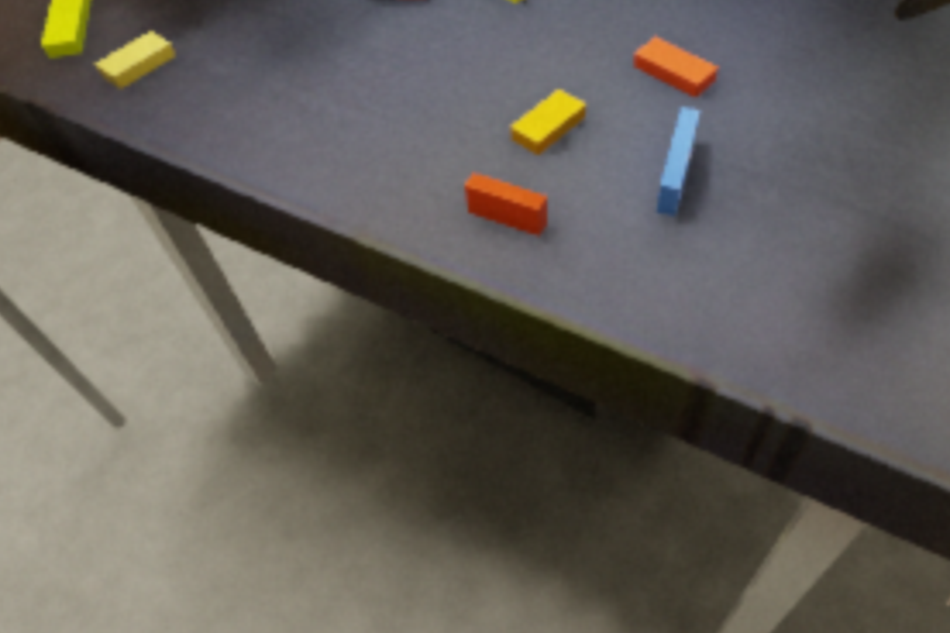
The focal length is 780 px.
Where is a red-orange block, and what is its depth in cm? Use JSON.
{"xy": [531, 208], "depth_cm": 53.2}
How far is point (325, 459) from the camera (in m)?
1.268
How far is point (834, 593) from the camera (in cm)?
111.4
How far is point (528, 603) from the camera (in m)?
1.123
